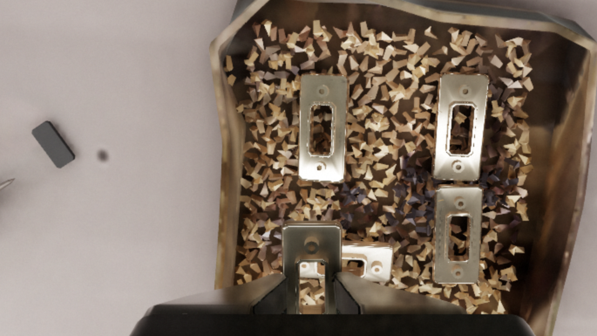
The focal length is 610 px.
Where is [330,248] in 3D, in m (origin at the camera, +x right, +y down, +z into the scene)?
(0.009, 0.023, 0.176)

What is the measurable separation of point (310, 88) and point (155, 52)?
62 millimetres

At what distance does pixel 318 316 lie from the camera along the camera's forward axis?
104 millimetres

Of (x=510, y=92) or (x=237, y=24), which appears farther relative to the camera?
(x=510, y=92)

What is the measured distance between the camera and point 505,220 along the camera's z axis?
9.15 inches

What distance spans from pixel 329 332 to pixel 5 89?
7.58 inches

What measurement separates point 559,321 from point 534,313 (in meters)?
0.032

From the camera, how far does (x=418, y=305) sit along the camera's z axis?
0.110 m

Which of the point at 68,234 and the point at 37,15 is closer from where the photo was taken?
the point at 37,15

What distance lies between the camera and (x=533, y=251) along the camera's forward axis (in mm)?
232

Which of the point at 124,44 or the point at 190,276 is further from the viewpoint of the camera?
the point at 190,276

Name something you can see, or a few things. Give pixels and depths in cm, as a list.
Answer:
- loose plate (471, 161): 21.8 cm
- small dark grey block (59, 158): 24.3 cm

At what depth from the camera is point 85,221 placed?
0.253 metres

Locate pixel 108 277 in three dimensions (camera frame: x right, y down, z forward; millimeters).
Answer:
(-79, 45, 259)

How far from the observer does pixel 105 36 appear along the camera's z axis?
23.1cm

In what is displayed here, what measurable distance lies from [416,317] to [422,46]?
0.442 ft

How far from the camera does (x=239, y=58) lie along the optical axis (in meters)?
0.226

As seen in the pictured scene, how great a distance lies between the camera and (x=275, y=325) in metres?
0.101
